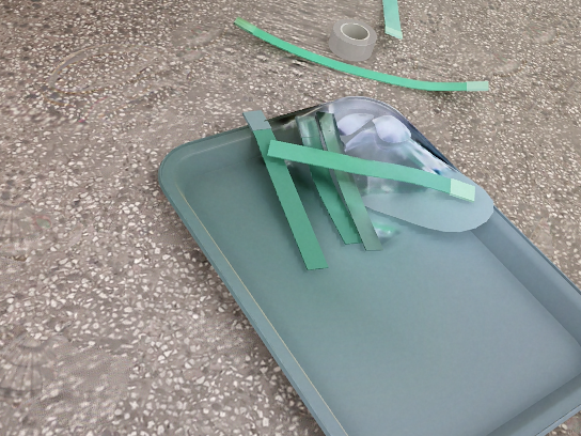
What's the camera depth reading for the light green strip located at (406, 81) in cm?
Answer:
61.1
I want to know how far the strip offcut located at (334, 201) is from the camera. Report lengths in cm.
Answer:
49.2
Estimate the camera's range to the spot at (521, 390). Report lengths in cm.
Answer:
42.0
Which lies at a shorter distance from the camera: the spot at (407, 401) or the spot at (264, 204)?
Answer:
spot at (407, 401)
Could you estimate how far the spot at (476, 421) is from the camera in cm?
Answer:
40.0
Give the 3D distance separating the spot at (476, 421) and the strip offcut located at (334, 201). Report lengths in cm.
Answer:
17.5
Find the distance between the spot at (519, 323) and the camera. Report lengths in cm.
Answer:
45.4
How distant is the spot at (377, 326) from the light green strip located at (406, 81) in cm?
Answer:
26.5
